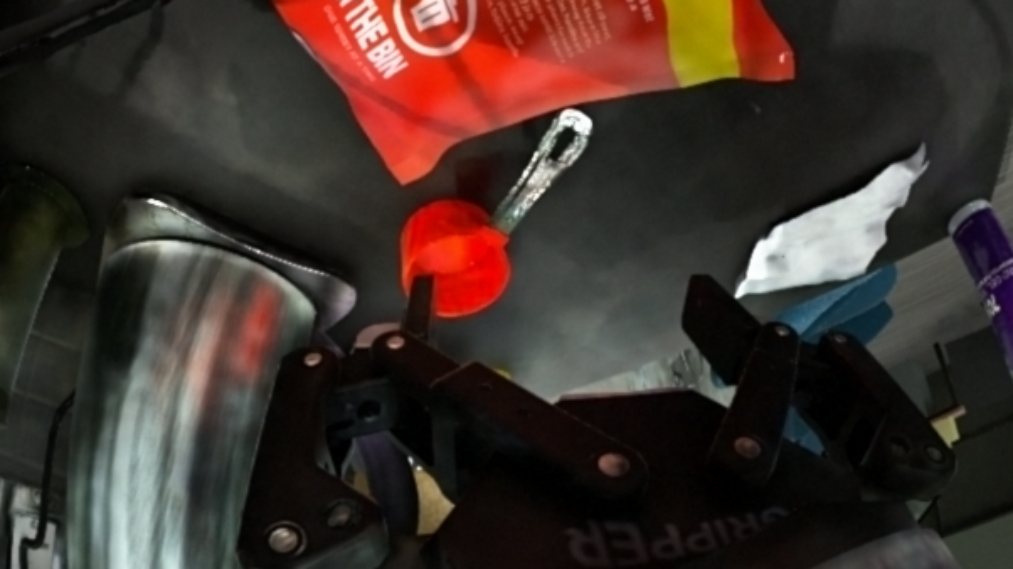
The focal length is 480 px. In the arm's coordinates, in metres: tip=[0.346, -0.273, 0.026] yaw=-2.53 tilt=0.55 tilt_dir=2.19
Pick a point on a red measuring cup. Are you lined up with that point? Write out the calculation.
Red measuring cup: pixel (478, 260)
Where the gripper would land: (540, 154)
Error right in the picture ≈ -0.025 m
Error up in the picture ≈ -0.083 m
Picture right, in the arm's axes = (cos(yaw), sin(yaw)) = (cos(-2.53), sin(-2.53)) = (-0.819, -0.574)
Picture up, in the arm's axes = (-sin(yaw), cos(yaw)) = (0.574, -0.819)
Move = error right · picture right + error up · picture up = -0.025 · (-0.819, -0.574) + (-0.083) · (0.574, -0.819) = (-0.027, 0.082) m
Goal = tip + move = (0.346, -0.273) + (-0.027, 0.082) = (0.319, -0.191) m
Length of the move = √((-0.027)² + 0.082²) = 0.086 m
Lined up (within 0.02 m)? 0.086 ≥ 0.02, so no
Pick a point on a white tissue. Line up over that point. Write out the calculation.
White tissue: pixel (776, 265)
Where the gripper would land: (540, 154)
Error right in the picture ≈ 0.183 m
Error up in the picture ≈ -0.094 m
Picture right, in the arm's axes = (cos(yaw), sin(yaw)) = (cos(-2.53), sin(-2.53)) = (-0.819, -0.574)
Picture up, in the arm's axes = (-sin(yaw), cos(yaw)) = (0.574, -0.819)
Move = error right · picture right + error up · picture up = 0.183 · (-0.819, -0.574) + (-0.094) · (0.574, -0.819) = (-0.204, -0.028) m
Goal = tip + move = (0.346, -0.273) + (-0.204, -0.028) = (0.142, -0.301) m
Length of the move = √((-0.204)² + (-0.028)²) = 0.206 m
Lined up already (within 0.02 m)? 0.206 ≥ 0.02, so no
